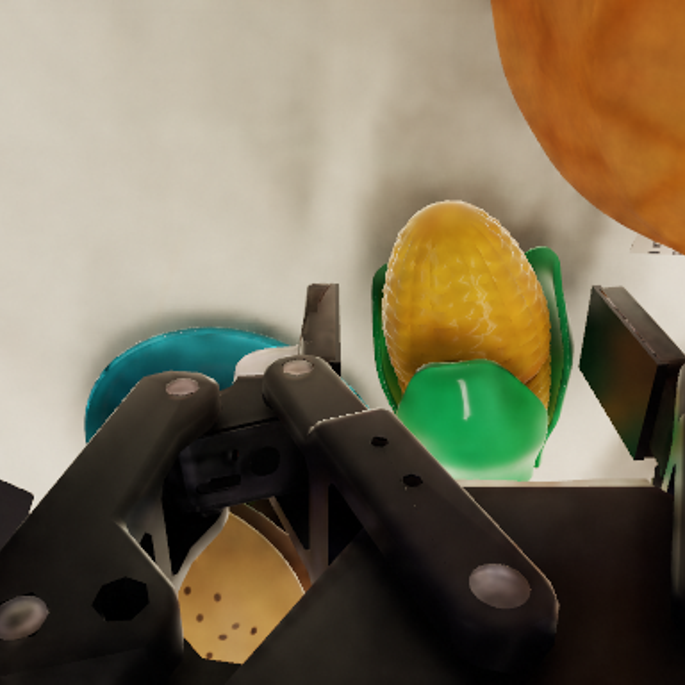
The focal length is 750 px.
To be in line with the point at (45, 325), the fingertips should slide 11.8 centimeters to the left.
To be in line with the point at (598, 216), the fingertips should slide 3.2 centimeters to the right.
The gripper's remaining advance to be level with the point at (45, 325) is 5.1 centimeters.
